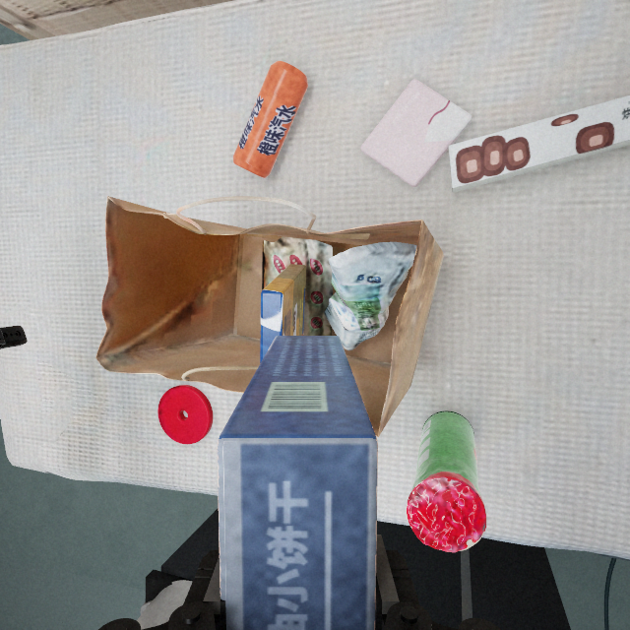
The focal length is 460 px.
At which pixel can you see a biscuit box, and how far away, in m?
(324, 550), 0.133 m

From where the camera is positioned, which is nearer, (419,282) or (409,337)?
(419,282)

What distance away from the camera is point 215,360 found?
520mm

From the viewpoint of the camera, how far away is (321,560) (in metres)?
0.133

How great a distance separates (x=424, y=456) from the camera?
491 millimetres

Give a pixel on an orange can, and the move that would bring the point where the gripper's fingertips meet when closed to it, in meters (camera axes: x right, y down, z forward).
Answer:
[282,90], offset (-0.037, -0.374, 0.412)

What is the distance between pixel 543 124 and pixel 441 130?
0.370 feet

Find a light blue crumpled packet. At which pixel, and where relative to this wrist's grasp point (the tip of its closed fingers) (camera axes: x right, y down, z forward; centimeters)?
(381, 270), offset (7.4, -13.8, 31.6)

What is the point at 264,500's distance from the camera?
131 millimetres

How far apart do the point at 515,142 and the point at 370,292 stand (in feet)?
0.788

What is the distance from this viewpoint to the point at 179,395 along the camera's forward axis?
71.0cm

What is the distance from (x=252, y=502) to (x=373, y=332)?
45.6 cm

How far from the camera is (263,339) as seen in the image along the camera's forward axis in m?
0.444

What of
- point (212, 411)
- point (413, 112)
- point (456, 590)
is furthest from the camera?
point (456, 590)

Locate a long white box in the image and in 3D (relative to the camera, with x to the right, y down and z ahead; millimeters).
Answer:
(493, 166), at (206, -171, 532)

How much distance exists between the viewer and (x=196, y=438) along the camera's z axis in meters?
0.710

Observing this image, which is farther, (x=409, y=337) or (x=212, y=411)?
(x=212, y=411)

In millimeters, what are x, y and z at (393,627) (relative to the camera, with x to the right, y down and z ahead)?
(21, 83, 123)

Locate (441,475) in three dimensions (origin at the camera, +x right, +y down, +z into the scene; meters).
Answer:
(0.114, 0.145, 0.416)

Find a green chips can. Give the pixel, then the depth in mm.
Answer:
(441, 475), 416 mm

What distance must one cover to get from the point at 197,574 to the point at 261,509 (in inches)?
1.71

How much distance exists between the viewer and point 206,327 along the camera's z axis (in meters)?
0.617
